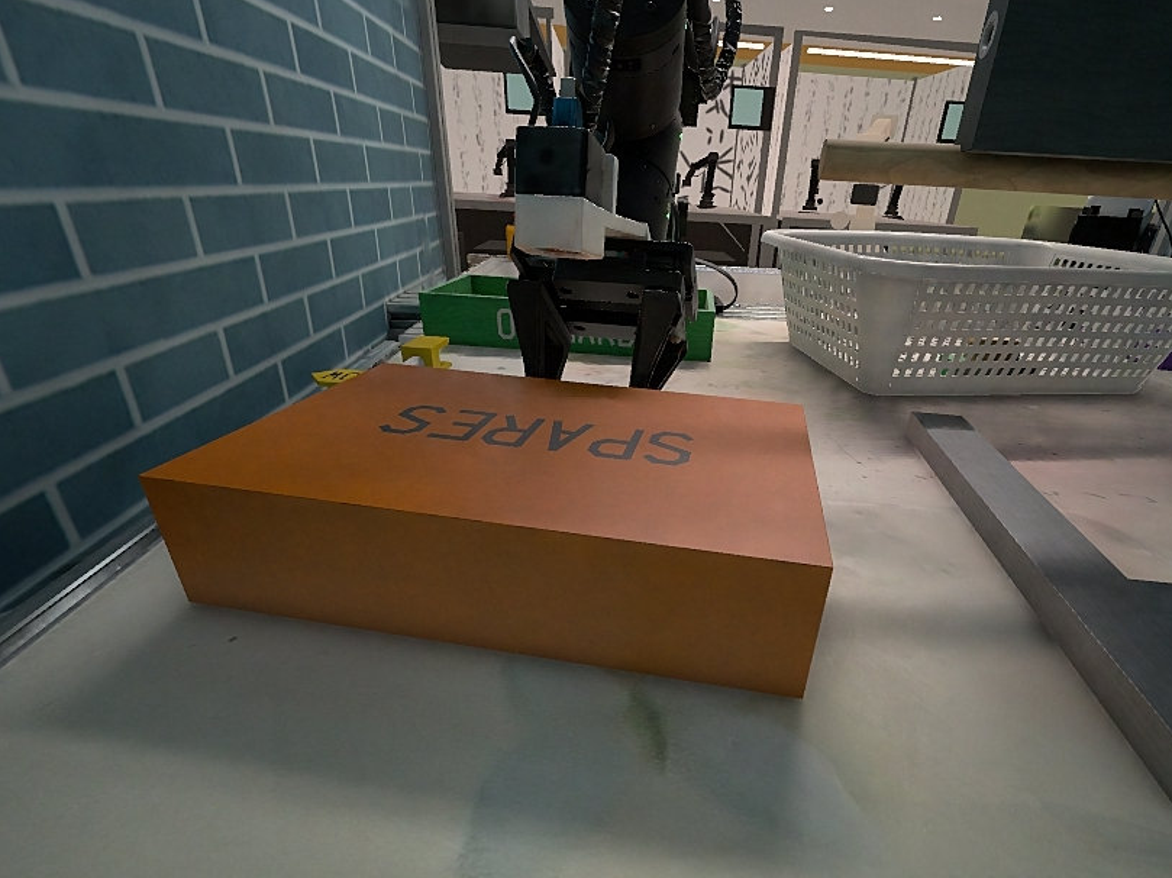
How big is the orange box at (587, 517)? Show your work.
Actual span ≈ 22.1 cm
Endpoints: (185, 454), (831, 556)
Span in pixels = √((831 − 185)² + (556 − 454)²) = 654 px
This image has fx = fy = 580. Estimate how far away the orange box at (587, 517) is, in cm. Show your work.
Depth = focal length × actual span / span in pixels = 580 × 22.1 / 654 = 19.6 cm
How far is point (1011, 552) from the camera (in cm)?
25.3
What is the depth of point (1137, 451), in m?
0.396
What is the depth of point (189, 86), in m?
0.359
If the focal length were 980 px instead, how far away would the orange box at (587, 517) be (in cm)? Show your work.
Depth = focal length × actual span / span in pixels = 980 × 22.1 / 654 = 33.1 cm
